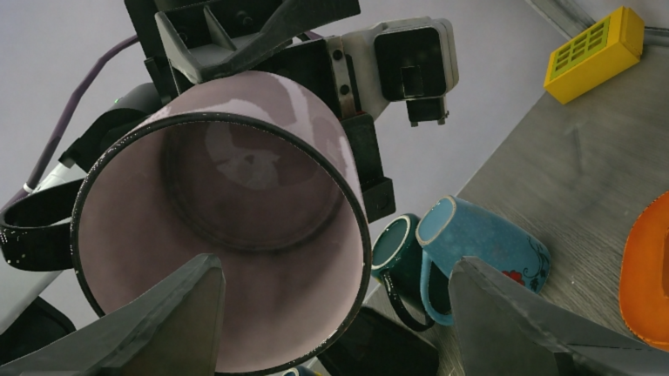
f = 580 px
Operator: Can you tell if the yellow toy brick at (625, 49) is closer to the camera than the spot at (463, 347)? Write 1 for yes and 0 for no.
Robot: 0
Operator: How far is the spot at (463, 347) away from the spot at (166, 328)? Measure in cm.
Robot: 7.0
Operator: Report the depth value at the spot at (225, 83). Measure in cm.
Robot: 20.3
